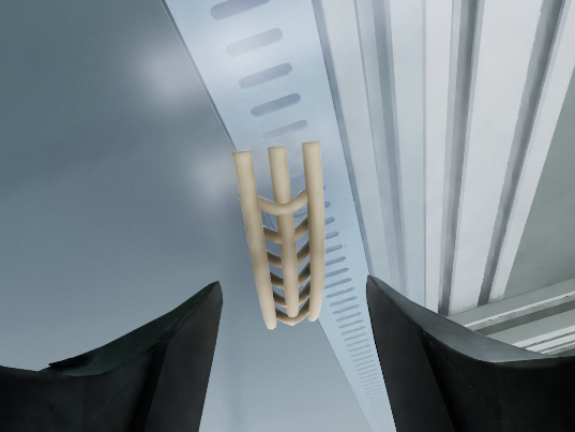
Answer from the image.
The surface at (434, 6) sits 4 inches from the camera.
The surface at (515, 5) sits 4 inches from the camera.
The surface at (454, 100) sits 5 inches from the camera.
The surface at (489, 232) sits 7 inches from the camera.
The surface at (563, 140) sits 47 inches from the camera.
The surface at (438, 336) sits 3 inches from the camera.
